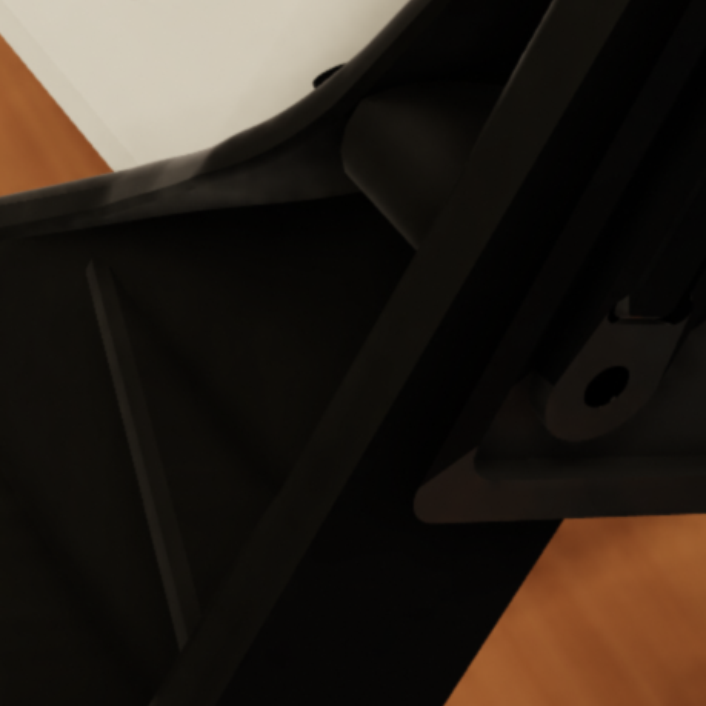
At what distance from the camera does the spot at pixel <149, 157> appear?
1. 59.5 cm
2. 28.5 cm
2
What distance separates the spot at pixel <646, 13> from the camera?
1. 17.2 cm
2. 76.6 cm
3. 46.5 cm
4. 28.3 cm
1
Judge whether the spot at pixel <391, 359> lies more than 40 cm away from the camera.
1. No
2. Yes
1
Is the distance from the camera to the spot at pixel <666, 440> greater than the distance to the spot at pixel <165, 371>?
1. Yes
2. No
2
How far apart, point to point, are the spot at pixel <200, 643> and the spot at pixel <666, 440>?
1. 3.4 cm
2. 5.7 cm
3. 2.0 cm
1
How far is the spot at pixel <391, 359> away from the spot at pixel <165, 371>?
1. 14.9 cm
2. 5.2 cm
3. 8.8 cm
2
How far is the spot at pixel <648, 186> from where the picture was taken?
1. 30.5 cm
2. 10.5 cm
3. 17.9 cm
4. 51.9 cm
3
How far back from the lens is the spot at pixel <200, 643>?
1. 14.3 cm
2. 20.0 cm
2
